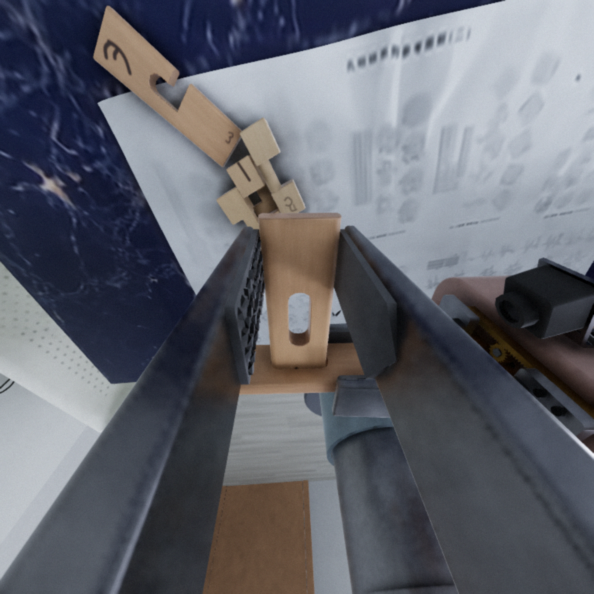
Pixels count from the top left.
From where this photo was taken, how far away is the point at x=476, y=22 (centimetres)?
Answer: Looks like 14.1 centimetres.
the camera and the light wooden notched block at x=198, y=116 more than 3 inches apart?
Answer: yes
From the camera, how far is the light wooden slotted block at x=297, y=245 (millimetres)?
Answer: Depth: 81 millimetres.
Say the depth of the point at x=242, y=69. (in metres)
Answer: Depth: 0.150 metres.
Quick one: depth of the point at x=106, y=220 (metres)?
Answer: 0.203 metres or so.
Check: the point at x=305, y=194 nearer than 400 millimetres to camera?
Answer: yes
